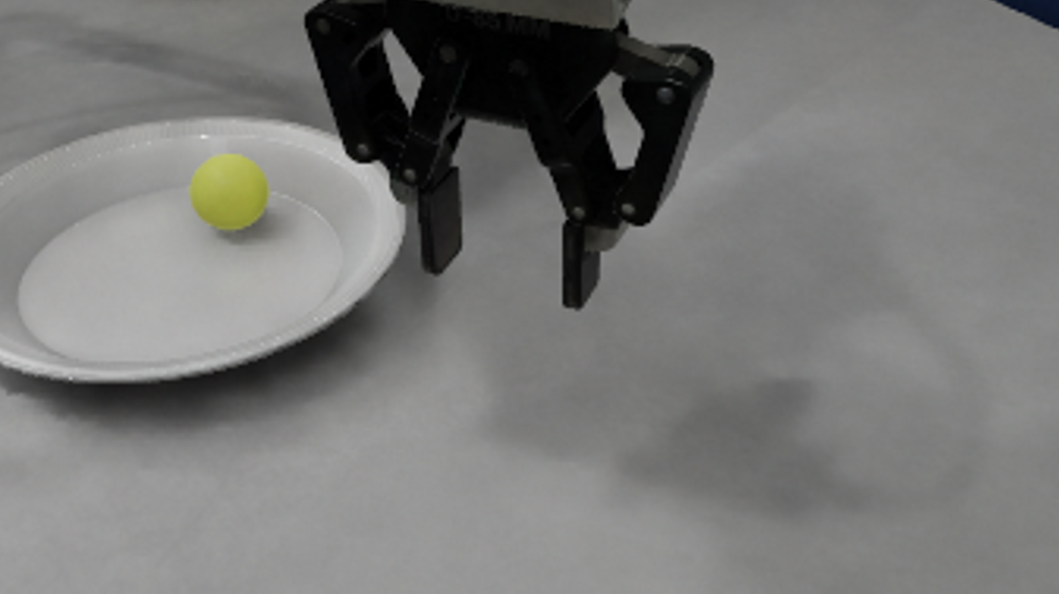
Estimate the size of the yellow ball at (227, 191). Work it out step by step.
Physical span ≈ 4.0 cm
Opposite edges: (188, 191), (269, 191)
Apparent span = 269 − 188 = 81 px
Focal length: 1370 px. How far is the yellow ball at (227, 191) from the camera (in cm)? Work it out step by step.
Distance from the camera = focal length × physical span / apparent span = 1370 × 4.0 / 81 = 67.7 cm
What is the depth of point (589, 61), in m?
0.44
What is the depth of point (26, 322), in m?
0.65
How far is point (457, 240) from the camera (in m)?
0.52
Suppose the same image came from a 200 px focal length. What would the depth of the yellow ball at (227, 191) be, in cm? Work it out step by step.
Distance from the camera = focal length × physical span / apparent span = 200 × 4.0 / 81 = 9.9 cm
